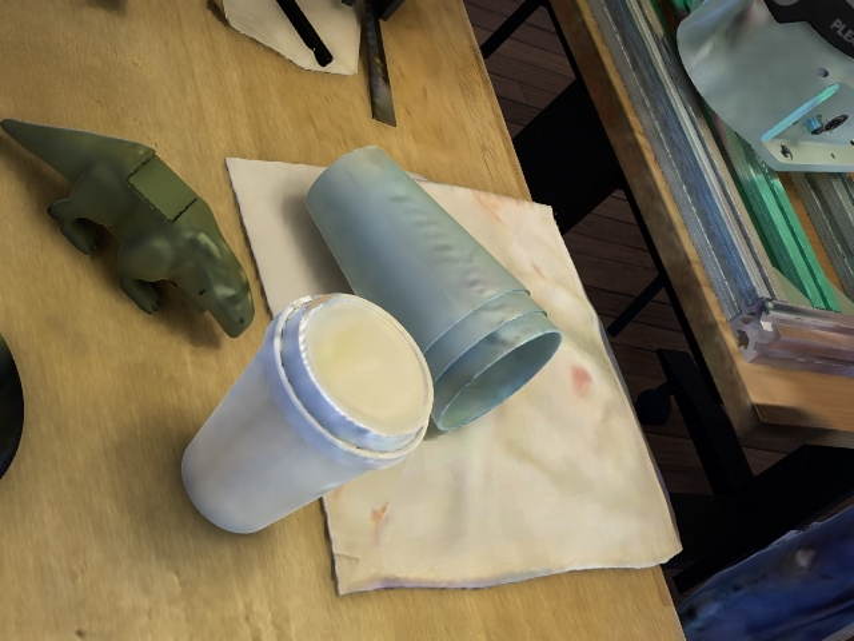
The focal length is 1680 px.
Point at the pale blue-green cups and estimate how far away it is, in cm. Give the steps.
Pixel: (441, 265)
Opposite edges: (357, 149), (510, 396)
Size in pixels = √((510 - 357)² + (396 - 149)²) = 291 px
Real size ≈ 17.1 cm
Depth = focal length · real size / size in pixels = 1680 · 17.1 / 291 = 98.7 cm
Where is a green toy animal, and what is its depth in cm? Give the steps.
Pixel: (146, 217)
Opposite edges: (40, 124), (246, 329)
Size in pixels = √((246 - 40)² + (329 - 124)²) = 291 px
Real size ≈ 15.0 cm
Depth = focal length · real size / size in pixels = 1680 · 15.0 / 291 = 86.6 cm
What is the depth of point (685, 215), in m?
1.383
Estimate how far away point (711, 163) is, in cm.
139.8
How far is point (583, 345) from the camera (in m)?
1.115
